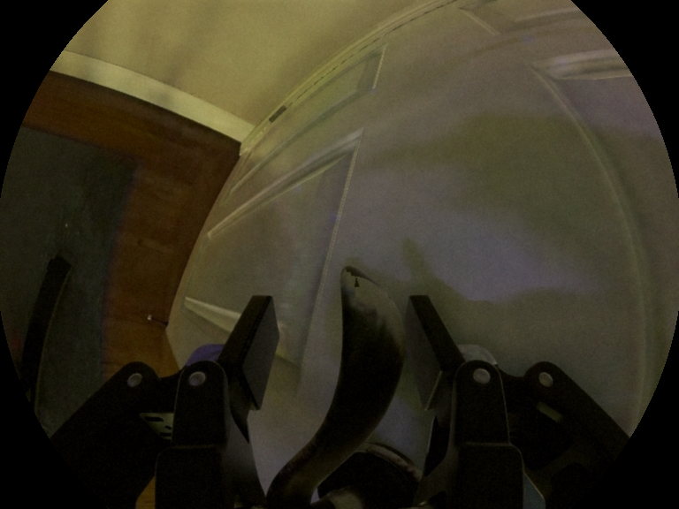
**Question:** How far do I shift left or right to line up with the spot at pixel (291,232) (cm)? Answer in JSON. Count left as positive.
**Answer:** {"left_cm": 4.8}

**Question:** The spot at pixel (446,209) or the spot at pixel (289,241) — which is the hand nearer to? Answer in JSON.
**Answer:** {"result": "spot at pixel (446,209)"}

**Question:** Ignoring left-right and up-down, how far ahead of the fingers along the gripper's axis is the spot at pixel (291,232) (cm)? Answer in JSON.
**Answer:** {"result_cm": 14.3}

